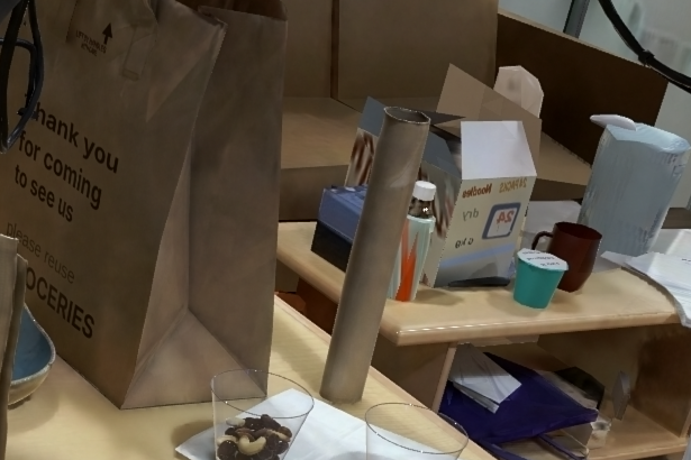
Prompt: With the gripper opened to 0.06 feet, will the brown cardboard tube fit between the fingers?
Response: No.

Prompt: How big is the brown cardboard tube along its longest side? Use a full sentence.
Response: Measured end to end, the brown cardboard tube is approximately 0.9 feet.

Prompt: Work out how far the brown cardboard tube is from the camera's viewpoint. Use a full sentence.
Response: The brown cardboard tube sits 4.4 feet from the camera.

